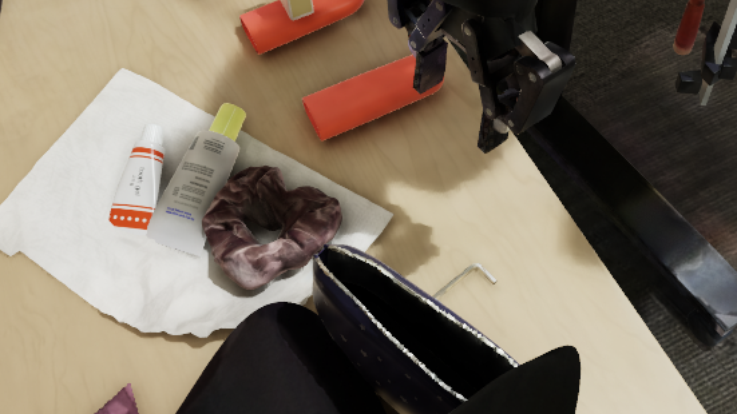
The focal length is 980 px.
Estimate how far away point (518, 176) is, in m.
0.759
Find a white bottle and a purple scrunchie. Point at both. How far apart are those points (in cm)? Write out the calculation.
White bottle: pixel (194, 168), depth ≈ 74.5 cm
Purple scrunchie: pixel (254, 267), depth ≈ 69.6 cm
Offset in the image plane ≈ 8.8 cm
Depth offset = 74.5 − 69.6 = 4.9 cm
Straight-line distance = √(offset in the image plane² + depth offset²) = √(8.8² + 4.9²) = 10.1 cm
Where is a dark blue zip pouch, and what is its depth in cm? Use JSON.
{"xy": [363, 317], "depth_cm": 57.0}
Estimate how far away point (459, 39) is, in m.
0.584
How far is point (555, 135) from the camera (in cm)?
158.3
